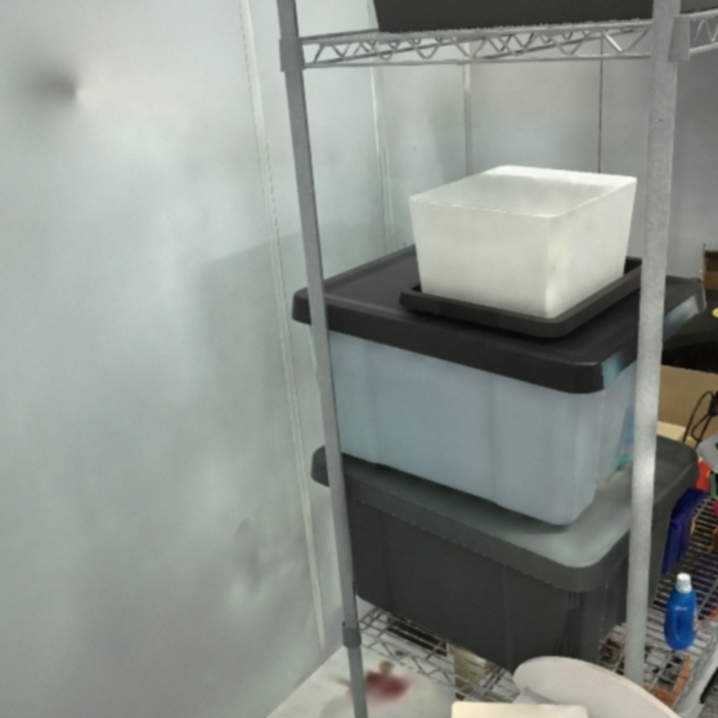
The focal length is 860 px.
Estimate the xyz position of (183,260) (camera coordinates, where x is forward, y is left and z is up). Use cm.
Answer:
(180.5, 36.6, 20.5)

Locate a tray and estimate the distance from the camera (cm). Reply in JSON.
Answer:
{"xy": [633, 266], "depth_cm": 139.1}

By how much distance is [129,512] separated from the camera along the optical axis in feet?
5.921

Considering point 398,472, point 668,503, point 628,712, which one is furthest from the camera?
point 398,472

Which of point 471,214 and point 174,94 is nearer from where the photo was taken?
point 471,214

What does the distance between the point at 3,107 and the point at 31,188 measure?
0.459 feet

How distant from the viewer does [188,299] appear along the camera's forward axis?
1835 mm

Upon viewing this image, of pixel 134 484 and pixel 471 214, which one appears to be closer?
pixel 471 214

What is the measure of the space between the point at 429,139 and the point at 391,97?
0.219 meters

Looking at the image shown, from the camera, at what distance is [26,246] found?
4.968 ft

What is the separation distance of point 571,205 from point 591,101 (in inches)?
51.75

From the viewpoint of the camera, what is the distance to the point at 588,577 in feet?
3.875

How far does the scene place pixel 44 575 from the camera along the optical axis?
166.2 centimetres

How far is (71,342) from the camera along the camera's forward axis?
162.1 centimetres

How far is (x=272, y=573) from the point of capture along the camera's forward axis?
7.287 feet

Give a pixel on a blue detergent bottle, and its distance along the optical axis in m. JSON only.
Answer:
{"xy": [687, 622], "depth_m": 1.393}

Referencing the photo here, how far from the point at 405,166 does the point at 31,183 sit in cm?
115.4

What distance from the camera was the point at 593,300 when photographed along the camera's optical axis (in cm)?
122.5

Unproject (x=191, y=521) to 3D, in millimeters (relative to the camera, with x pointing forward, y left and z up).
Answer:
(1954, 378, -367)
